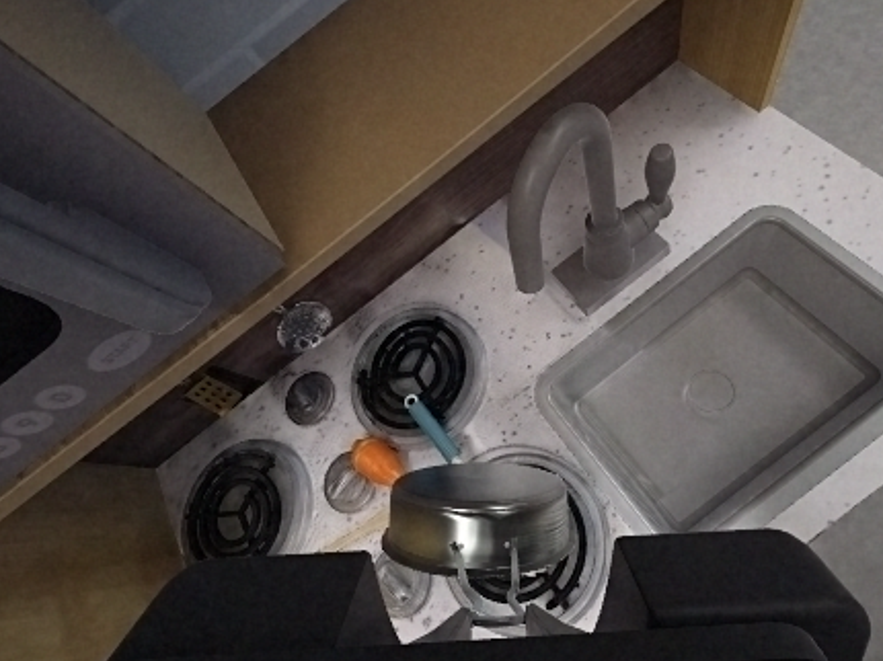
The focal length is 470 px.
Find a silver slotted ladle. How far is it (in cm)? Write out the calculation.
Pixel: (288, 331)
Edge pixels: (277, 329), (330, 324)
Span in pixels = √((330 - 277)² + (329 - 324)²) = 53 px
Actual span ≈ 4.7 cm
Depth = focal length · actual span / span in pixels = 470 · 4.7 / 53 = 41.7 cm
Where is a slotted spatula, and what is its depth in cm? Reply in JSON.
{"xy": [214, 384], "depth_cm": 41.7}
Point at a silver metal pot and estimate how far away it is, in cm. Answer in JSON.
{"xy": [434, 528], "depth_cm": 19.9}
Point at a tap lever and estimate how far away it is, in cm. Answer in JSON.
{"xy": [660, 159], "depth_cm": 32.4}
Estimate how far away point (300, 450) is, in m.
0.44
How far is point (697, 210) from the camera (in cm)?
41.3
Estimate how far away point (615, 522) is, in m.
0.35
